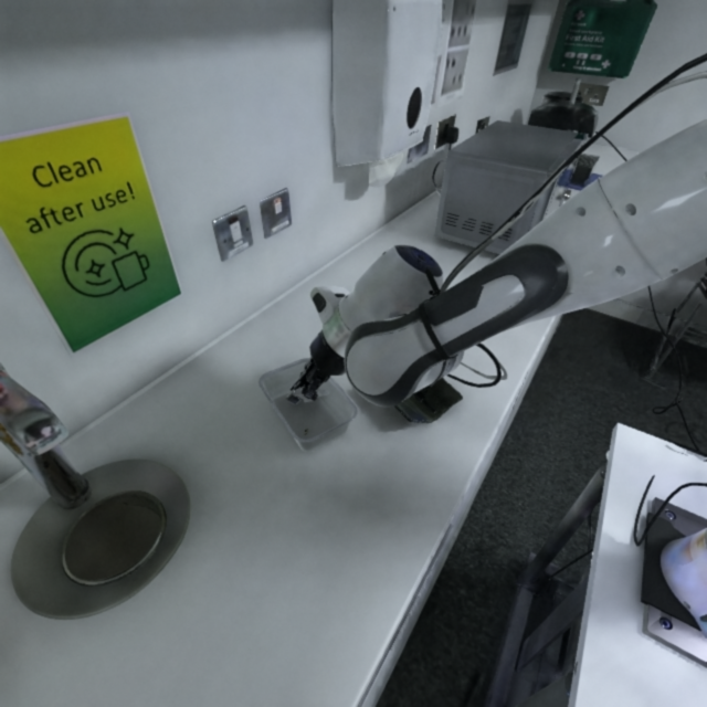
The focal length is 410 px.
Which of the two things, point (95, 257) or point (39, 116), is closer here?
point (39, 116)

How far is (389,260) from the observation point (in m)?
0.512

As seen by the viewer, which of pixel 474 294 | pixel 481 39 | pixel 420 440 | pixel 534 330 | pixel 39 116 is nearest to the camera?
pixel 474 294

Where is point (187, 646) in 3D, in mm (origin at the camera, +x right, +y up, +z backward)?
(-190, -336, -472)

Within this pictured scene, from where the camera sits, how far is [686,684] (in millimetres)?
579

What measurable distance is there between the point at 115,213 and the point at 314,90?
19.14 inches

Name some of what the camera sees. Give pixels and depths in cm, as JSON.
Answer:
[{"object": "towel dispenser", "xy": [386, 48], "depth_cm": 78.6}, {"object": "round grey plate", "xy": [125, 541], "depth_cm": 55.0}]

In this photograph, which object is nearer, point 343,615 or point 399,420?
point 343,615

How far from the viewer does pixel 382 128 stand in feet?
2.891

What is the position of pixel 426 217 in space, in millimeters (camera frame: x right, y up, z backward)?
(247, 460, -1388)

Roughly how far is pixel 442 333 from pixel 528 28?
1982 millimetres

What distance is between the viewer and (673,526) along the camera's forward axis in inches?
28.90

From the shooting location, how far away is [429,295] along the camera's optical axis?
1.676 ft

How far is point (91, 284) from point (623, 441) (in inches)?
41.23

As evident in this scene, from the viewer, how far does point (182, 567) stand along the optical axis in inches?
21.11

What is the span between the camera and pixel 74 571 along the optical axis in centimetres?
52.2

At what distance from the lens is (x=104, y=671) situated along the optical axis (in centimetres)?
45.3

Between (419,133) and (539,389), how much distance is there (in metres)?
1.478
